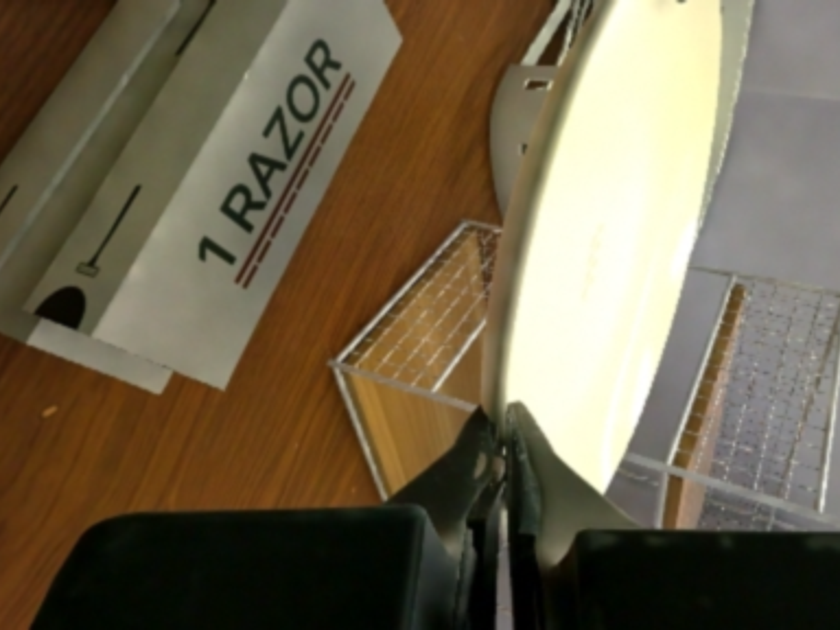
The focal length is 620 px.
Input: From the wrist camera view, is the white razor box near <204, 193> on the gripper's left side? Answer yes or no.
Output: Yes
Input: Determine if the end effector, advanced 4 centimetres along its pointing direction, would still be short of the white razor box near <204, 193>. Answer yes or no.
Output: Yes
